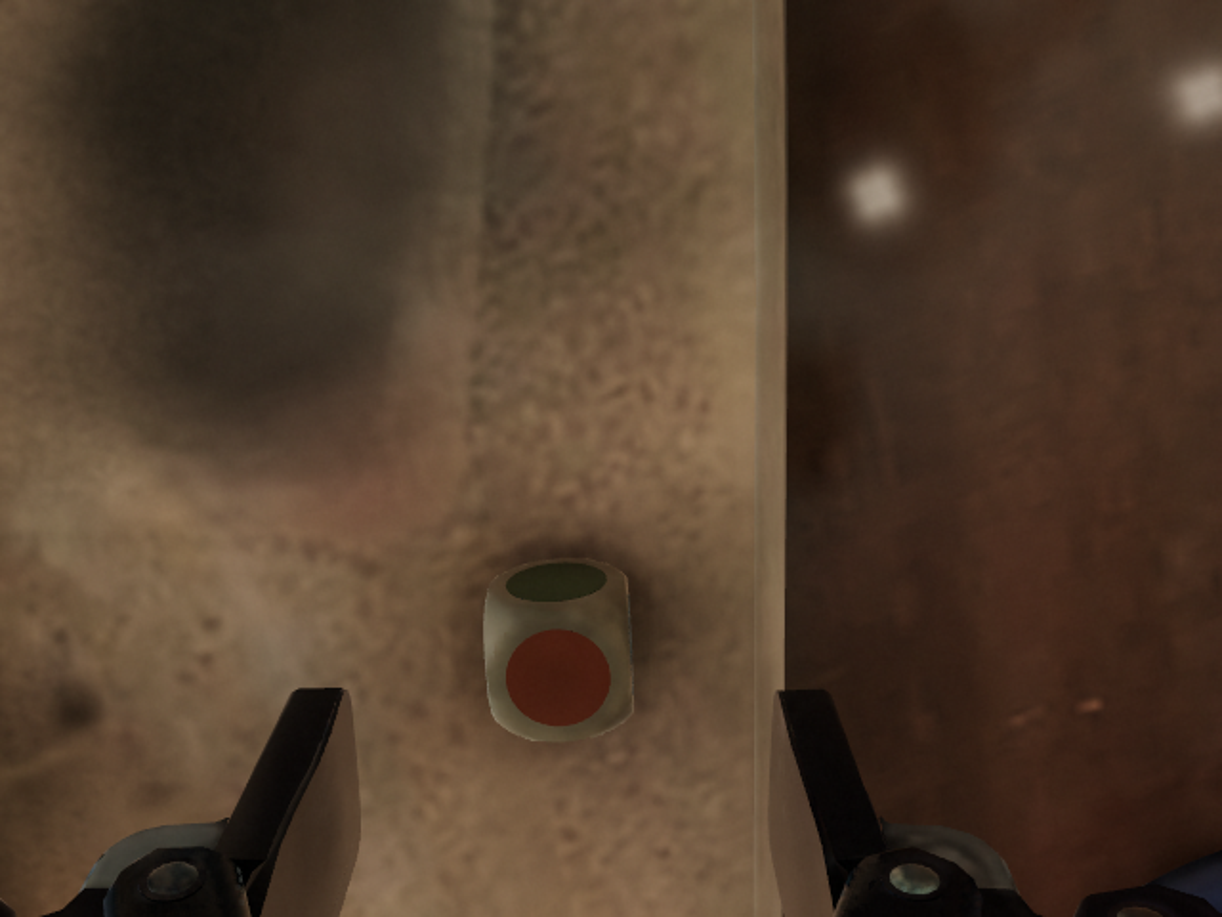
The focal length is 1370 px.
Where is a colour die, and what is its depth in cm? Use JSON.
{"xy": [577, 654], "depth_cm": 19.2}
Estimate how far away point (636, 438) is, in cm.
20.7
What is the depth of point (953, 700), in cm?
22.6
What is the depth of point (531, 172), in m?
0.196
